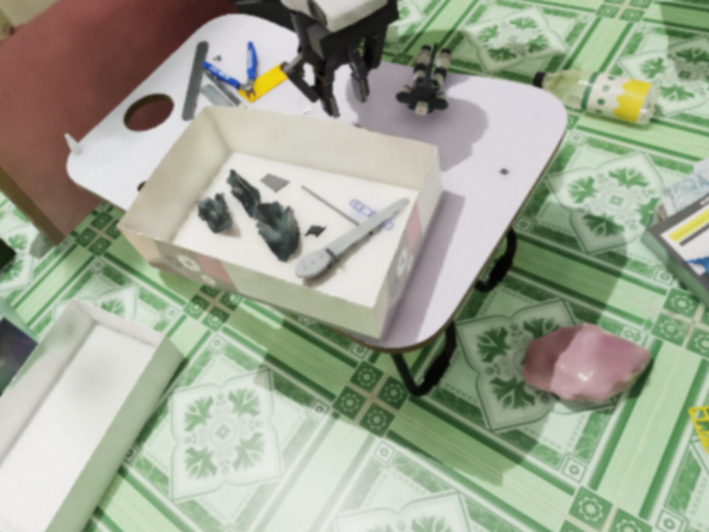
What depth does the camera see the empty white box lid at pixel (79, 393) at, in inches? 36.7 inches
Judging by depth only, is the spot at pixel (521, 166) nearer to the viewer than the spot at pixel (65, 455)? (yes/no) yes
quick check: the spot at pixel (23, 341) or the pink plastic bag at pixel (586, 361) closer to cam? the pink plastic bag at pixel (586, 361)
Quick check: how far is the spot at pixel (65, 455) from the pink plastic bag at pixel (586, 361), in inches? 28.8 inches
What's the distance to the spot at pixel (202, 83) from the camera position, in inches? 34.8 inches
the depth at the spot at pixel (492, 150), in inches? 28.5 inches
